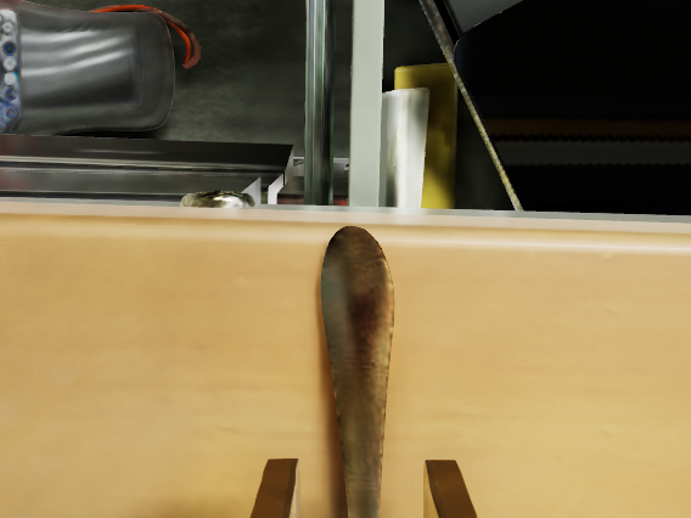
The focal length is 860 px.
Measure how far the metal spoon at [361, 424] and point [161, 176] are from each other. Use mm. Reply in plain English.
Answer: About 178 millimeters apart.
Measure how far point [97, 148] and point [375, 232] are from each other. Use mm. Reply in plain English.
Answer: About 336 millimeters apart.
Measure how far point [218, 97] and point [622, 341] are from each other. Use mm. Reply in plain English.
Answer: About 973 millimeters apart.
Measure how far point [13, 305] and point [578, 82] are from each other. Use mm. Reply in plain English.
Answer: About 207 millimeters apart.
Find the distance between the metal spoon at [361, 424] and the camera. Use mm. Reply in plain English.
Answer: The camera is 207 millimeters from the metal spoon at [361, 424].
Point [578, 82] is how far from the camera in mm? Reply in plain English.
Answer: That's 309 millimeters.
Compare the depth of point [218, 97] and point [622, 341]; which is closer to the camera? Reply in plain English.
Answer: Point [622, 341] is the nearer one.
Which one is farther, camera-wise: point [97, 148] or point [375, 232]? Reply in plain English.
Answer: Point [97, 148] is farther.
